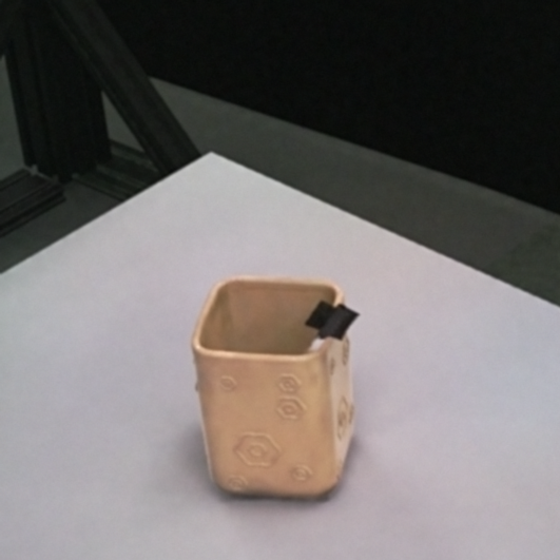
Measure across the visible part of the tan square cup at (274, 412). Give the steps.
Physical size ≈ 13.2 cm
Endpoints: (265, 276), (280, 496)
Size in pixels = sqrt((280 - 265)^2 + (496 - 276)^2) = 221 px
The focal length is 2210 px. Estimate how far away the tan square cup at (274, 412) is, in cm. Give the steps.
Distance from the camera = focal length * physical size / size in pixels = 2210 * 13.2 / 221 = 132.0 cm
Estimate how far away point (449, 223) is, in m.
2.82
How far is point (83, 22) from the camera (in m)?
2.76
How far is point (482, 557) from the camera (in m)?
1.27
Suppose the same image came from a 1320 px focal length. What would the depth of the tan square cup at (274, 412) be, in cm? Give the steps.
Distance from the camera = focal length * physical size / size in pixels = 1320 * 13.2 / 221 = 78.8 cm
